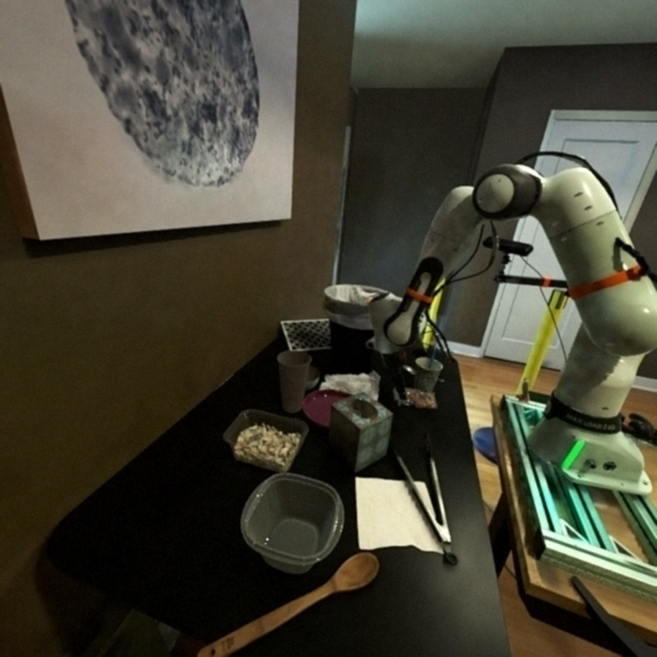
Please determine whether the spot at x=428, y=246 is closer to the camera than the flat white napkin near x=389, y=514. No.
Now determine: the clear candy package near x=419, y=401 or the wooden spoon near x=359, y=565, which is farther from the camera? The clear candy package.
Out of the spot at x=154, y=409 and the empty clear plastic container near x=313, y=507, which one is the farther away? The spot at x=154, y=409.
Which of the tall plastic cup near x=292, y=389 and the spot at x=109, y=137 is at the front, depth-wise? The spot at x=109, y=137.
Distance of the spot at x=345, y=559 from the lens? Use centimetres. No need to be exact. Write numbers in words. Fifty-eight centimetres.
